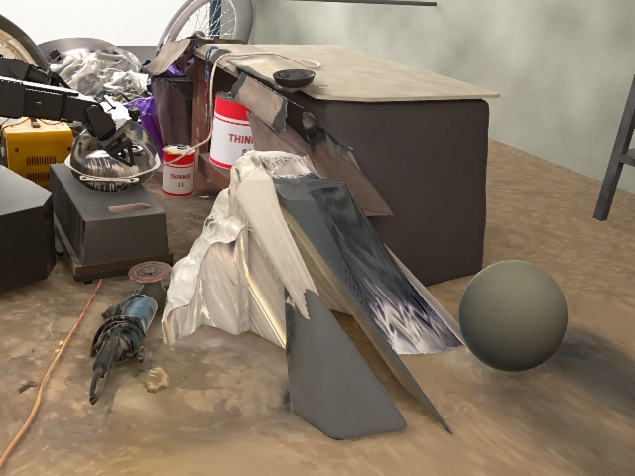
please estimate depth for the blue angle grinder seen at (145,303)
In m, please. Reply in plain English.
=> Seen from the camera, the blue angle grinder seen at (145,303) lies at a depth of 1.74 meters.
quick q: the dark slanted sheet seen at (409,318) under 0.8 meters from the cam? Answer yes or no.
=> No
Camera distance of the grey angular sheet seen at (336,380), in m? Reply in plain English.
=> The estimated depth of the grey angular sheet seen at (336,380) from the camera is 1.51 meters.
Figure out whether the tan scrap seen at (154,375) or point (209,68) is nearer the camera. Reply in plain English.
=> In the depth comparison of point (209,68) and the tan scrap seen at (154,375), the closer one is the tan scrap seen at (154,375).
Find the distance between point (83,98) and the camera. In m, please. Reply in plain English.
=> Measured from the camera, point (83,98) is 1.78 meters away.
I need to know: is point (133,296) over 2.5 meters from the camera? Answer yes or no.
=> No
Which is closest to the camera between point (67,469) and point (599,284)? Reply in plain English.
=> Of point (67,469) and point (599,284), the shallower in depth is point (67,469).
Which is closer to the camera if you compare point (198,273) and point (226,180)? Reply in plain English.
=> Out of point (198,273) and point (226,180), closest to the camera is point (198,273).
